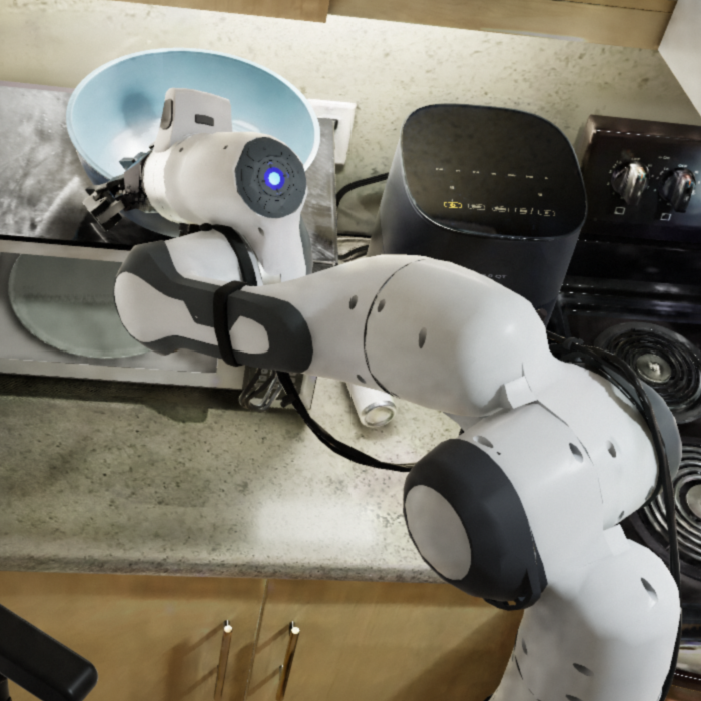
Question: In this picture, how far from the camera is pixel (x=161, y=513)?
Options: 1.53m | 2.42m | 3.84m | 0.96m
Answer: 1.53m

Question: Estimate the camera's range to pixel (x=211, y=419).
Options: 1.64m | 2.98m
Answer: 1.64m

Question: Depth of pixel (x=660, y=389) from the viewer?
Options: 7.62m | 3.61m | 0.81m | 1.71m
Answer: 1.71m

